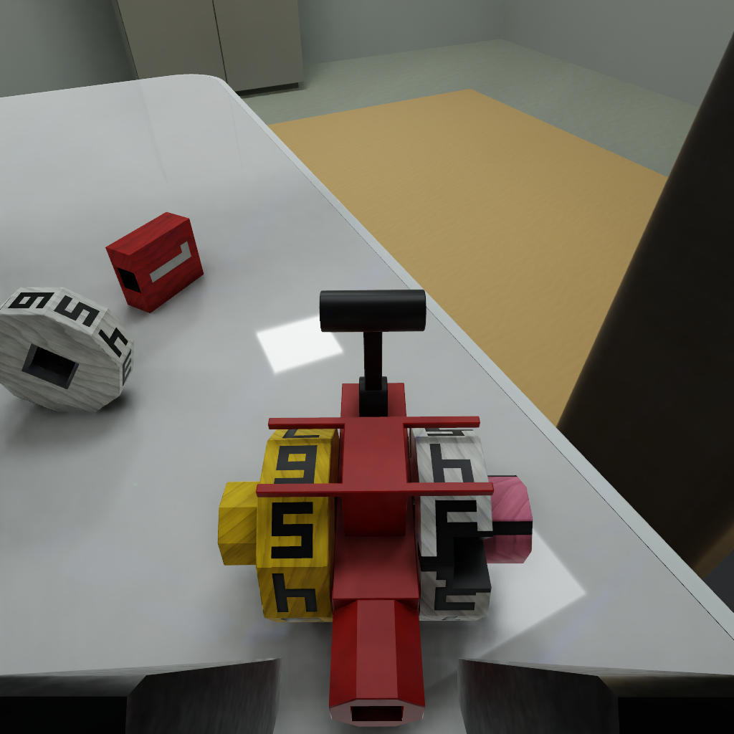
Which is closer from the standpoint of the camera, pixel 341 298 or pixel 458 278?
pixel 341 298

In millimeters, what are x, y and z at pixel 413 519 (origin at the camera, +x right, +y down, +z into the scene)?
(14, 47, 164)

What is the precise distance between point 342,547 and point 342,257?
0.244m

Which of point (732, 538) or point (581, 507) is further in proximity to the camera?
point (732, 538)

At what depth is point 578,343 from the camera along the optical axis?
1.439 m

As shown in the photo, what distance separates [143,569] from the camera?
20.3cm

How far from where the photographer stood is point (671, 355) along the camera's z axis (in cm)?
42.0

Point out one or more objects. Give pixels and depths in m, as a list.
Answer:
- white wheel (41, 342): 0.232 m
- red block (148, 257): 0.305 m

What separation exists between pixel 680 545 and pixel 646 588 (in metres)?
0.327

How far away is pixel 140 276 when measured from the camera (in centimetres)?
30.5

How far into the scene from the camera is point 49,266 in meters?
0.362

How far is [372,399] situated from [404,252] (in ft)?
5.447

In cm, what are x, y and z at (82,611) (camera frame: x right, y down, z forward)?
(-10.2, 8.8, 19.2)

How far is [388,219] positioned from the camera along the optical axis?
1.963 m

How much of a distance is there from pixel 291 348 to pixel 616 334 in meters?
0.306

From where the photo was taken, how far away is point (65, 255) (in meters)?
0.372

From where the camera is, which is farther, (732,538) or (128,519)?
(732,538)

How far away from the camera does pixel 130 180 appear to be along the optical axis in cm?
46.0
